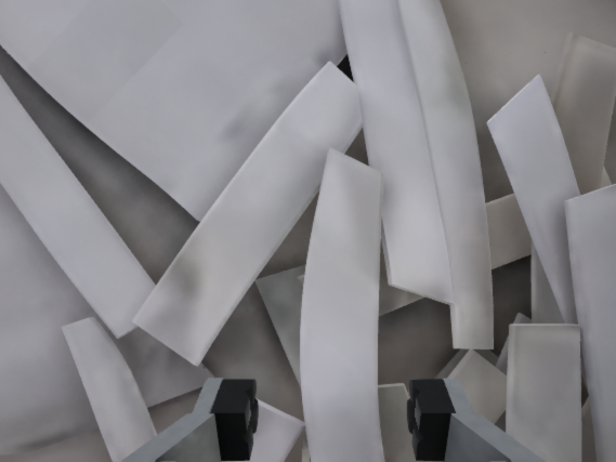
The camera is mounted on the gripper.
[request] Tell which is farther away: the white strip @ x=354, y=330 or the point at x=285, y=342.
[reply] The point at x=285, y=342.
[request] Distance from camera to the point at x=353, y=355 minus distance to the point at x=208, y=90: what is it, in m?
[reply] -0.045 metres.
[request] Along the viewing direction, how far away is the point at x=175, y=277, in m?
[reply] 0.177 metres.
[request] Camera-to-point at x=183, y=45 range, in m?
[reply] 0.201 metres.
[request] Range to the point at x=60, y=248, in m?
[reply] 0.183 metres.
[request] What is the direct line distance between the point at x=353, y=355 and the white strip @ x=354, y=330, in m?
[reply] 0.009 metres.
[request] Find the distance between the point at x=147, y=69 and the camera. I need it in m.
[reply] 0.200 metres.
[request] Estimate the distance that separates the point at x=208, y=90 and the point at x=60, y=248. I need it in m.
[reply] 0.093 metres.
